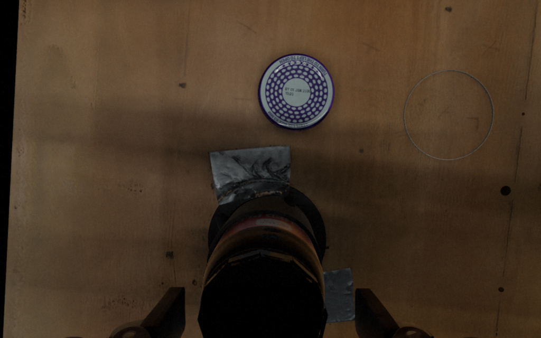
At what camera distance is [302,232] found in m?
0.198

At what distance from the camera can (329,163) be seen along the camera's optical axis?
272mm

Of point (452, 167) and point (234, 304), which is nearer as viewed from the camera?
point (234, 304)

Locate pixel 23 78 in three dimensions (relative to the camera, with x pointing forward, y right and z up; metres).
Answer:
(0.270, -0.219, 0.080)

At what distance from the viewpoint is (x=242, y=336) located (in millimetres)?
150

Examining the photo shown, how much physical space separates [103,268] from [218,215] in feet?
0.390

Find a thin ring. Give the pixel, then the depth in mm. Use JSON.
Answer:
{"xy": [487, 133], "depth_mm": 268}

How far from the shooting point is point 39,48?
0.269m

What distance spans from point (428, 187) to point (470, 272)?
8.8 cm

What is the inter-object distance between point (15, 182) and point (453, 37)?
41.1 cm

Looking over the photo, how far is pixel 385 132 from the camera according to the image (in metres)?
0.271

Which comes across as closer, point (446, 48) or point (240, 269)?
point (240, 269)

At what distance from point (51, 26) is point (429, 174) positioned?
0.359 m

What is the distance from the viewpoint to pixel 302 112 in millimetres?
264

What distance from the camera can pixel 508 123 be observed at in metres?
0.270

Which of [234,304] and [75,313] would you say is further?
[75,313]

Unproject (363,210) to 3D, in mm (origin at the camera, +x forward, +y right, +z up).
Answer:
(274, 84, -38)

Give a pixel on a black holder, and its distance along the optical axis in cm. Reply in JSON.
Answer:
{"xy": [299, 208], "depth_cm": 26.5}

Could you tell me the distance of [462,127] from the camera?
0.270m
